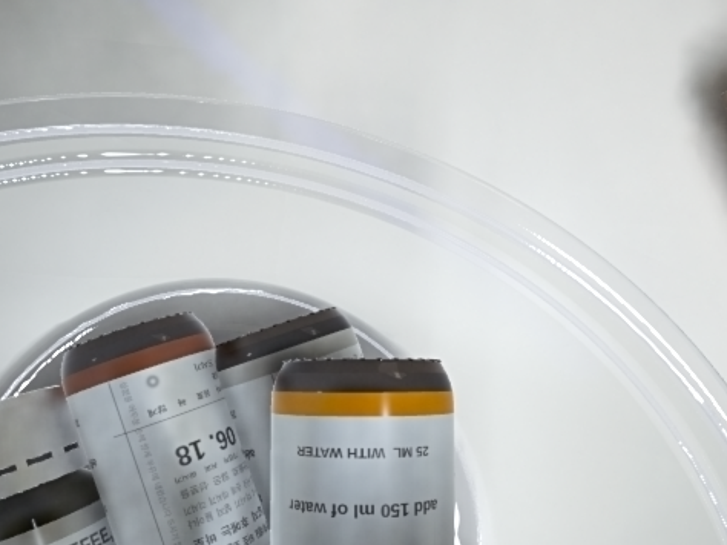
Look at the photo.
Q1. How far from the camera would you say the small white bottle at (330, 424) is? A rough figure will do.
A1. 8 cm.

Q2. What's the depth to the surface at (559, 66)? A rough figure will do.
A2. 14 cm.

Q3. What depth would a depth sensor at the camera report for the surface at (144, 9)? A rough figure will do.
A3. 13 cm.

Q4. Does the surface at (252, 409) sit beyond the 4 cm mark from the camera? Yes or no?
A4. Yes.

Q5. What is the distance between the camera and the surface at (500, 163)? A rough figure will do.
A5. 14 cm.

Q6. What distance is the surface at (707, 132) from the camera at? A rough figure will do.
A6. 15 cm.

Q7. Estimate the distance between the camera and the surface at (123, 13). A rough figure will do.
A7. 13 cm.

